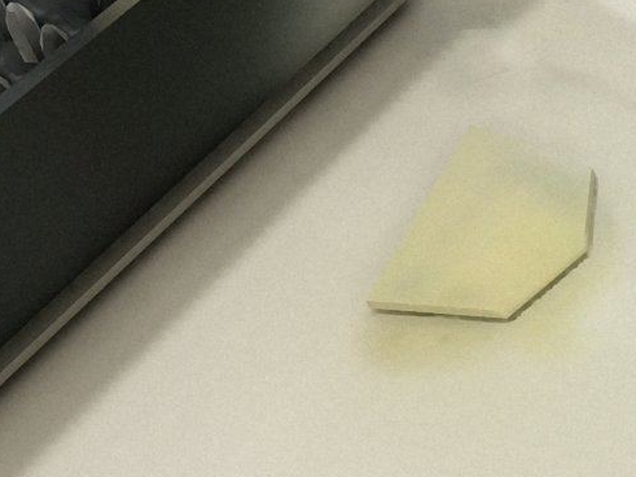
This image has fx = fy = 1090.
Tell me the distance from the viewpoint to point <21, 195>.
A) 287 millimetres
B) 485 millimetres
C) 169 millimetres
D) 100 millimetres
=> C) 169 millimetres
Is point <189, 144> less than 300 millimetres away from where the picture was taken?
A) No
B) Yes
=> B) Yes
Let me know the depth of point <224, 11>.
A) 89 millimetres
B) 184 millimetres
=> B) 184 millimetres
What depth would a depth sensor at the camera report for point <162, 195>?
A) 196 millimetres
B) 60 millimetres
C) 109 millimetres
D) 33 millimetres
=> A) 196 millimetres
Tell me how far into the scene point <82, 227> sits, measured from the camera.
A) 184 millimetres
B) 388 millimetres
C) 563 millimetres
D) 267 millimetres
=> A) 184 millimetres
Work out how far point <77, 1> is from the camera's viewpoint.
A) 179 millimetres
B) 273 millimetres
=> A) 179 millimetres
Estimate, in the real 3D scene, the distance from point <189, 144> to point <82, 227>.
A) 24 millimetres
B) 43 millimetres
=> A) 24 millimetres
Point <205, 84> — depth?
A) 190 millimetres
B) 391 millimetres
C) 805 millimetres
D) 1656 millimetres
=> A) 190 millimetres
